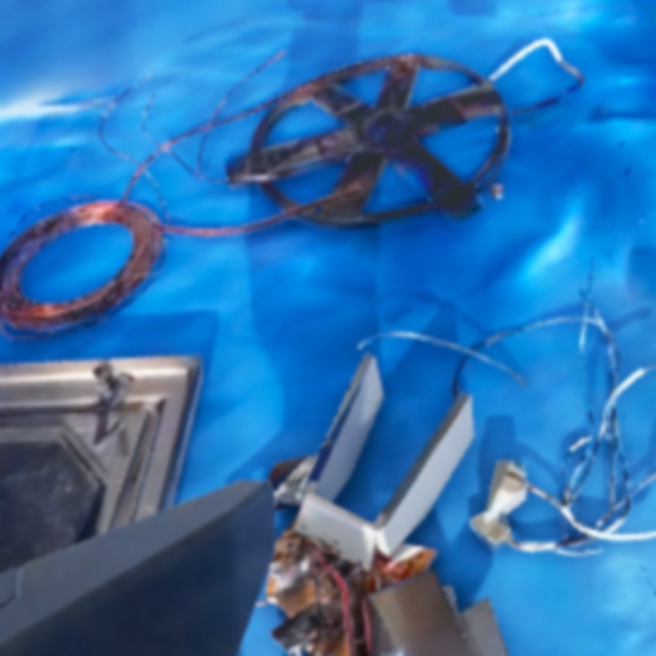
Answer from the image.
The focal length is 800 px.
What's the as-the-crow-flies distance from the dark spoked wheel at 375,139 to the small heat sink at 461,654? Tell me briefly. 36.3 cm
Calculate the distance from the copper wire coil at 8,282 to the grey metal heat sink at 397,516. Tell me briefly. Estimated: 31.2 cm.
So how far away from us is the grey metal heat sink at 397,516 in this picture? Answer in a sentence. It's about 37.5 cm away.
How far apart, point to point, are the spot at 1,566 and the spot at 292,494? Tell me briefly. About 13.9 cm.
